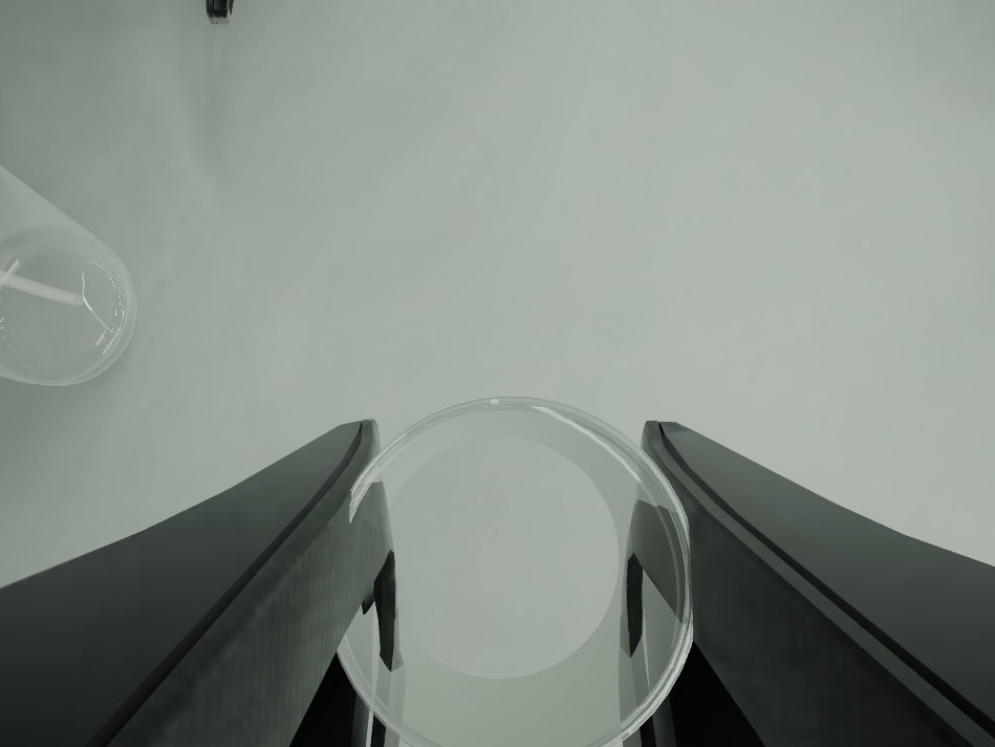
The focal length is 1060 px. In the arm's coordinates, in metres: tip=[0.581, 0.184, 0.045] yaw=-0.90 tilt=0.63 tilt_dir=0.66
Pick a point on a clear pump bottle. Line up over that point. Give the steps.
Clear pump bottle: at (1, 265)
Where the gripper would land: (482, 505)
Gap right in the picture: about -0.072 m
Gap up in the picture: about 0.034 m
Picture right, in the arm's axes = (cos(yaw), sin(yaw)) = (cos(-0.90), sin(-0.90)) = (0.622, -0.783)
Picture up, in the arm's axes = (-sin(yaw), cos(yaw)) = (0.783, 0.622)
Move = gap right * picture right + gap up * picture up = -0.072 * (0.622, -0.783) + 0.034 * (0.783, 0.622) = (-0.018, 0.078) m
Target = tip + move = (0.581, 0.184) + (-0.018, 0.078) = (0.563, 0.262) m
Distance to move = sqrt((-0.018)^2 + 0.078^2) = 0.080 m
Lined up before moving (within 0.02 m)? 0.080 >= 0.02, so no
